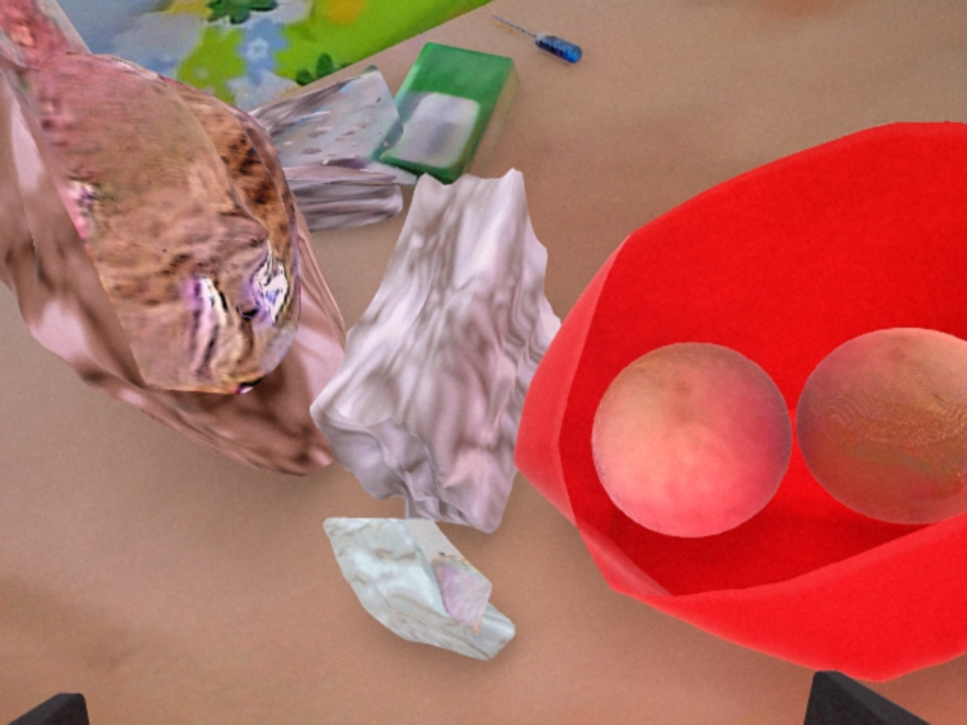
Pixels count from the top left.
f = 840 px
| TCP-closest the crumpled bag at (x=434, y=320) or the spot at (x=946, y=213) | the crumpled bag at (x=434, y=320) |
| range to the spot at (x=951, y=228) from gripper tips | 25 cm |
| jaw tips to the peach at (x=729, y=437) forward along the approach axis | 15 cm |
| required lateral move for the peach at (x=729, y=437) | right |
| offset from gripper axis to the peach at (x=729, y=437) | right by 9 cm, down by 4 cm |
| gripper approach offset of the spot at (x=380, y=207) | 43 cm |
